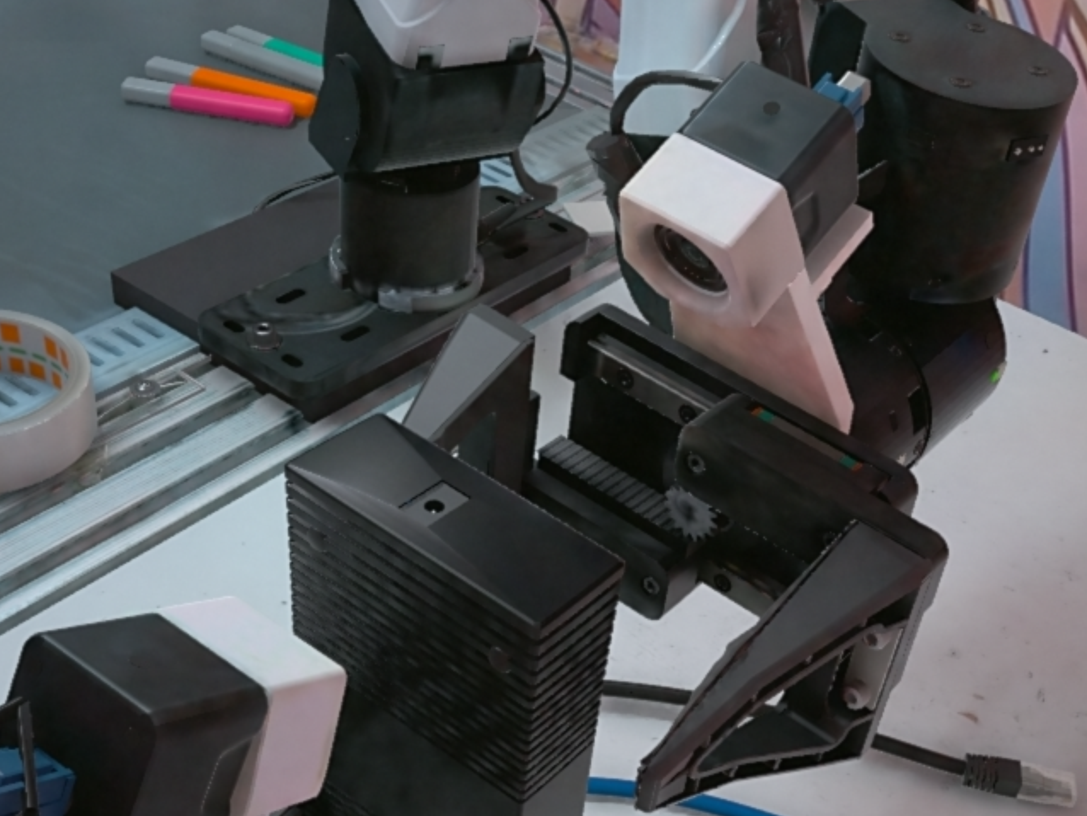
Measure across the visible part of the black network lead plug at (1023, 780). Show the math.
True size ≈ 4.2 cm
Endpoints: (966, 769), (1076, 791)
Size in pixels = √((1076 - 966)² + (791 - 769)²) = 112 px
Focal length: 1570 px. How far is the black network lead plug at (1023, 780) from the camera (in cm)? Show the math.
Distance from the camera = focal length × true size / size in pixels = 1570 × 4.2 / 112 = 58.9 cm
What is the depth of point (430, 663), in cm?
31.7
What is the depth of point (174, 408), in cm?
68.7
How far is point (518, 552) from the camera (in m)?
0.304
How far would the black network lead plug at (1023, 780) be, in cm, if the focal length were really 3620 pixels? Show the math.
Distance from the camera = focal length × true size / size in pixels = 3620 × 4.2 / 112 = 135.8 cm
